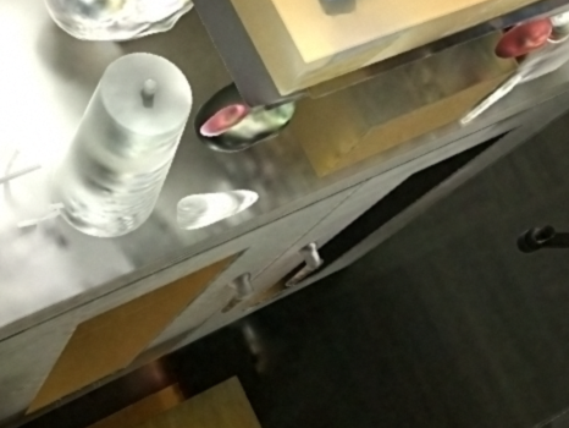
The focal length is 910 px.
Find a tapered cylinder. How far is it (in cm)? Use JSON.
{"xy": [136, 102], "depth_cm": 61.5}
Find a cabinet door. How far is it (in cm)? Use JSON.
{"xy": [116, 347], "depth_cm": 129.2}
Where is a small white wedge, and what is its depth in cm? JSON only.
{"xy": [219, 208], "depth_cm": 74.3}
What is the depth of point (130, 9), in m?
0.775
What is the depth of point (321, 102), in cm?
81.1
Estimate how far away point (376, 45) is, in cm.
60.8
